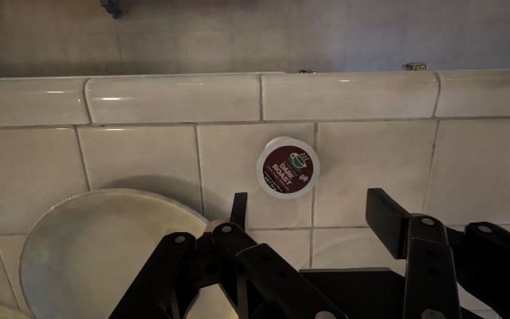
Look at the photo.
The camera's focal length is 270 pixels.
In the wrist view, the vertical jog that puts the tool tip in line with the small cup is 1.1 centimeters up.
Relative to my fingers, pixel 82,188 is on my left.
Distance from the fingertips to pixel 186,170: 13.7 centimeters.
Measured along the approach axis, the fingertips are short of the small cup by 5.0 centimeters.
